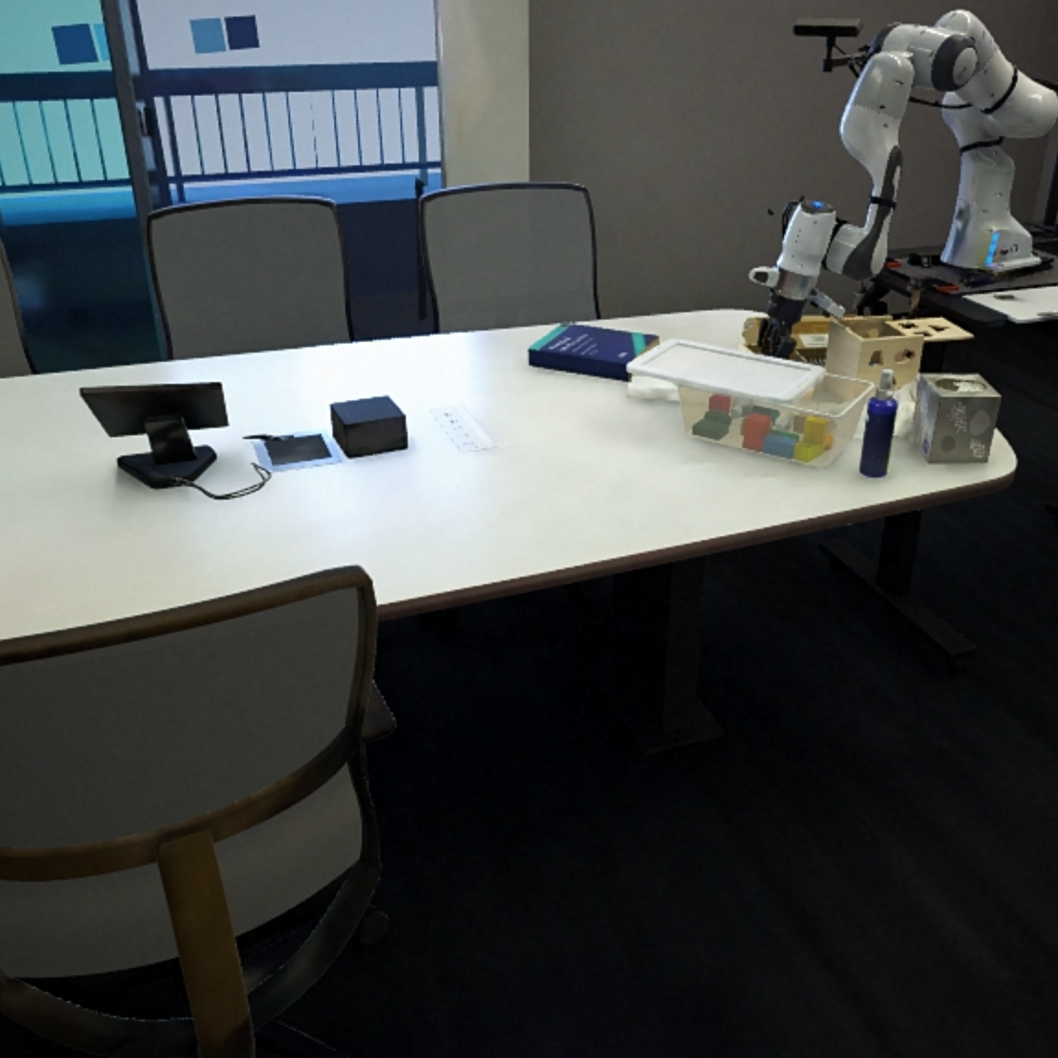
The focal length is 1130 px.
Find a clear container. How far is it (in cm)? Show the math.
Pixel: (717, 419)
Edge pixels: (677, 392), (857, 426)
Span in pixels = sqrt((857 - 677)^2 + (426 - 392)^2) = 183 px
Actual span ≈ 33.5 cm
Depth = focal length * actual span / span in pixels = 1130 * 33.5 / 183 = 206.9 cm
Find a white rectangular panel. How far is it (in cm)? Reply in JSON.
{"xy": [1057, 303], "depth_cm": 239.3}
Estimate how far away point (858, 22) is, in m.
2.753
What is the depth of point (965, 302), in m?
2.435
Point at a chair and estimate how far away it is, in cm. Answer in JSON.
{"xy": [131, 748], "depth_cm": 118.1}
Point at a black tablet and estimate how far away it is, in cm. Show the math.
Pixel: (190, 405)
Edge pixels: (153, 384), (157, 490)
Span in pixels = sqrt((157 - 153)^2 + (490 - 384)^2) = 106 px
Actual span ≈ 18.5 cm
Depth = focal length * actual span / span in pixels = 1130 * 18.5 / 106 = 197.2 cm
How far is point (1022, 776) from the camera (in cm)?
242.5
